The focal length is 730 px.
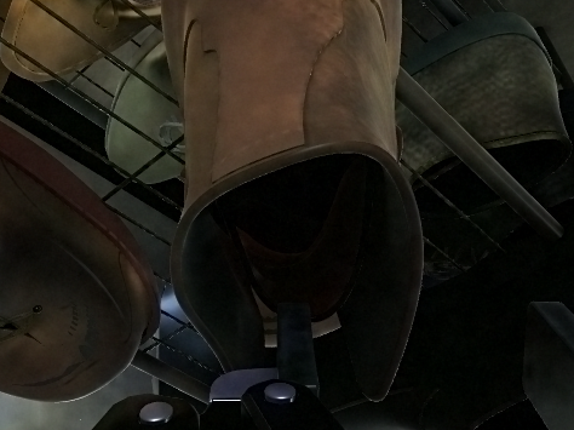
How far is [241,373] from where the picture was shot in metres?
0.136

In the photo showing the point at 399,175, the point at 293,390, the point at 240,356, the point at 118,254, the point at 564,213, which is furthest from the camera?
the point at 564,213

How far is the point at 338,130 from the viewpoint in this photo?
0.497 ft

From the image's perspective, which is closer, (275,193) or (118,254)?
(275,193)

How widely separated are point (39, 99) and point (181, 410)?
91.4cm

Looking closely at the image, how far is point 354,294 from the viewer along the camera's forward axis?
9.57 inches

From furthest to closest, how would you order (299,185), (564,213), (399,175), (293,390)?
1. (564,213)
2. (299,185)
3. (399,175)
4. (293,390)

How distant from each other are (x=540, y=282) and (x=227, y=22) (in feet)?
0.966

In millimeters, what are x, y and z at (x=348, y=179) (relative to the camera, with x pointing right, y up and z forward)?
(22, 13, 258)

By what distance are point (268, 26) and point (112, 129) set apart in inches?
16.69

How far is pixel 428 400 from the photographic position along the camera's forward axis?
0.443 meters

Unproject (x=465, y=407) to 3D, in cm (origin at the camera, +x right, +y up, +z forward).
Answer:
(10.2, -11.0, 42.8)

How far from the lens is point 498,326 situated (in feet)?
1.421

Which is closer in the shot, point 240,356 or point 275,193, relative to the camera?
point 240,356

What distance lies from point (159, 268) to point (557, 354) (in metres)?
0.850

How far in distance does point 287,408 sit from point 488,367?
33.6cm

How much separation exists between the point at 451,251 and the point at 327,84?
485mm

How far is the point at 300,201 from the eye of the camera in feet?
1.279

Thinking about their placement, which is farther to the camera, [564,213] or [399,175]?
[564,213]

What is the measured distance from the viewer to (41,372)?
0.398 meters

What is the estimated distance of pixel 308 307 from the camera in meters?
0.159

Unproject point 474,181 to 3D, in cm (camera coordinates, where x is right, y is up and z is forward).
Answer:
(14.7, 2.7, 57.4)

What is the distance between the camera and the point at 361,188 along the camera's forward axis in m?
0.237
